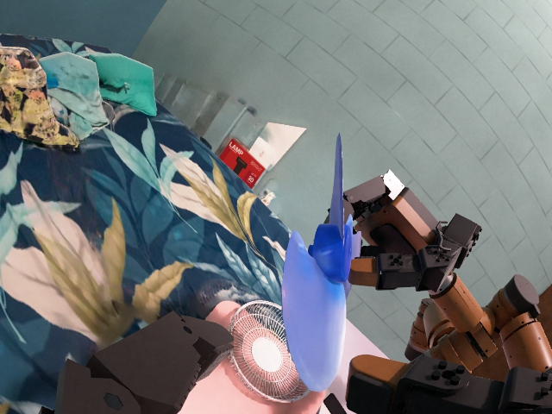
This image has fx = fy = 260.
1. Am I right that the white flat panel at (261,149) is closer to the camera than the blue fan blade at (318,354), or not? Answer yes or no.
no
2. Could you estimate how far pixel (310,286) is from the camera? Measure in centimetres.
about 16.9 centimetres
3. So how far away from us is pixel (505,323) in this picture? Measure in centimetres.
about 50.1 centimetres
